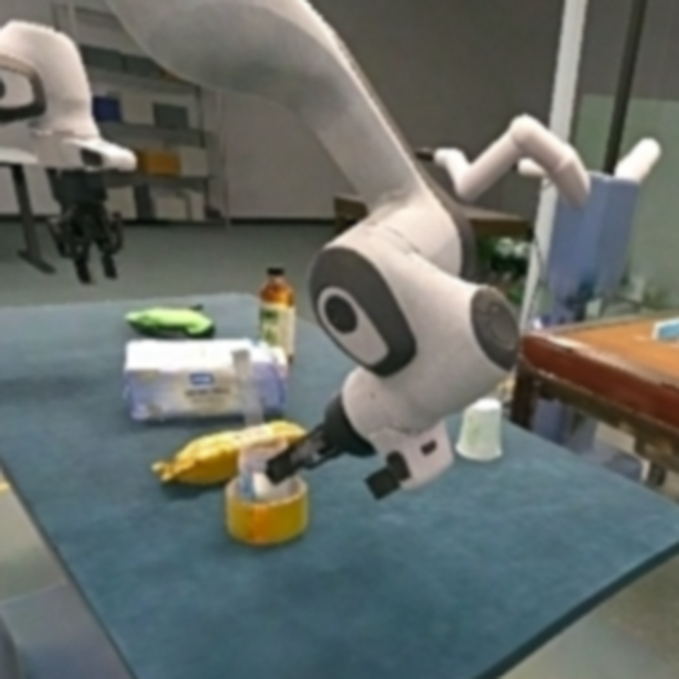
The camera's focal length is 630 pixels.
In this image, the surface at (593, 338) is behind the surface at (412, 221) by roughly 114 cm.
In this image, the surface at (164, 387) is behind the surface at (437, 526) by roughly 29 cm.
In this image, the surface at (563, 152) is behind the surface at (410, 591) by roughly 122 cm.
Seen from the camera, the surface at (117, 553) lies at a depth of 75 cm.
